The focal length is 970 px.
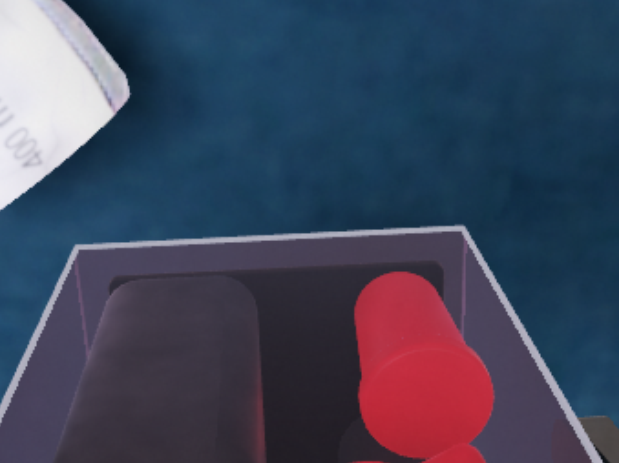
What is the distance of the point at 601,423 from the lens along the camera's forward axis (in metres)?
0.138

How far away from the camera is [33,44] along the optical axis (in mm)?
227

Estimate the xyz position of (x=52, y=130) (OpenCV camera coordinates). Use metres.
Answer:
(-0.061, -0.024, 0.227)

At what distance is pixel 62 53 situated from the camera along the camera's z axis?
0.232m

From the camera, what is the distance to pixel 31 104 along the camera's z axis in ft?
0.737

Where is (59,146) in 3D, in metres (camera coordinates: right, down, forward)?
(-0.060, -0.020, 0.228)

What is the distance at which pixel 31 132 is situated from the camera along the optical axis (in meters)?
0.225

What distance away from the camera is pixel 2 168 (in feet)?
0.738

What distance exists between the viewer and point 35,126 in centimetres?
22.5

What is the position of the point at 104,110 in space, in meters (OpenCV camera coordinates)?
(-0.051, -0.030, 0.237)

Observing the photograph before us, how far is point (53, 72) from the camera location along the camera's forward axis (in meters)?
0.228

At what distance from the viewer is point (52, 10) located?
0.236m
